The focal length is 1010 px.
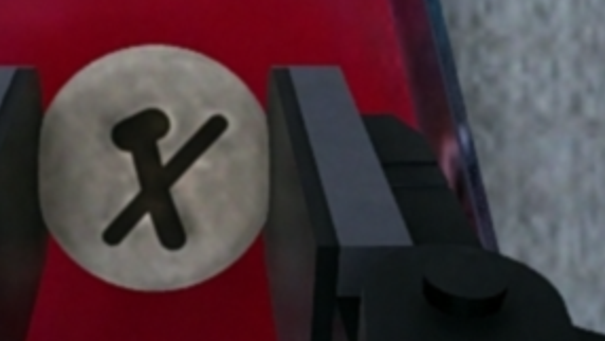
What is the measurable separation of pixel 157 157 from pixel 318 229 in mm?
34

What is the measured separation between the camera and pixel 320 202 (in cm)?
7.5

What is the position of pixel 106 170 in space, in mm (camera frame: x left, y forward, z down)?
(20, 101, 0)

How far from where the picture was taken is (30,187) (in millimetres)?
95

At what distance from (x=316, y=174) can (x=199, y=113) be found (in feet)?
0.085

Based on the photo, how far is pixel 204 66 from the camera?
0.102 meters

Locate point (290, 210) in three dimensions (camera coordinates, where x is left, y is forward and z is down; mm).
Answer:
(1, 84, 3)

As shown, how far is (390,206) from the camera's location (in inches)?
2.95

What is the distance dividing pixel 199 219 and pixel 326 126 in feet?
0.069

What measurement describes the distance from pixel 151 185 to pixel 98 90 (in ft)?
0.036

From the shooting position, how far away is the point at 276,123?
0.096m

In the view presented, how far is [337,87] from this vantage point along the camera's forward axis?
9.5 cm

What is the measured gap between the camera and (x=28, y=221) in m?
0.094

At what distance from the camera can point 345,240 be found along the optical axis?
0.070 meters

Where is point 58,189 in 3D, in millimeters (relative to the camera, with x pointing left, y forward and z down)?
(24, 100, 2)

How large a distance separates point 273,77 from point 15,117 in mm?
25

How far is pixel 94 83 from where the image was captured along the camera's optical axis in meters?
0.100
